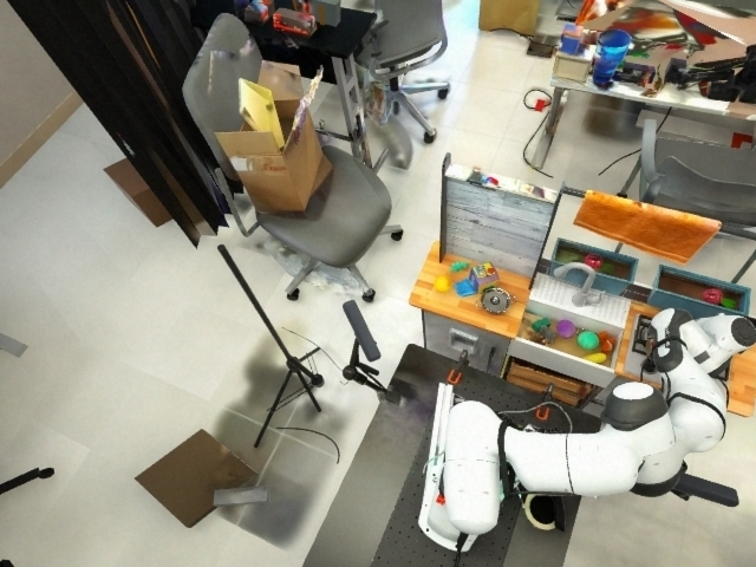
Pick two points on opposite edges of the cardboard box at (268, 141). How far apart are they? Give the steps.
Real size ≈ 61.5 cm
Opposite edges: (263, 209), (274, 62)
Size in the image = √((274 − 263)² + (209 − 62)²) = 147 px
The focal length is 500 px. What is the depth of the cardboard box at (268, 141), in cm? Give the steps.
Depth = focal length × real size / size in the image = 500 × 61.5 / 147 = 209.2 cm
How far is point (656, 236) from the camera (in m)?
1.355
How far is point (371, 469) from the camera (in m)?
1.411
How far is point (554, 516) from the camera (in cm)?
126.7
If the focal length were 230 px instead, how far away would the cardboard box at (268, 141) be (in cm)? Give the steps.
Depth = focal length × real size / size in the image = 230 × 61.5 / 147 = 96.2 cm
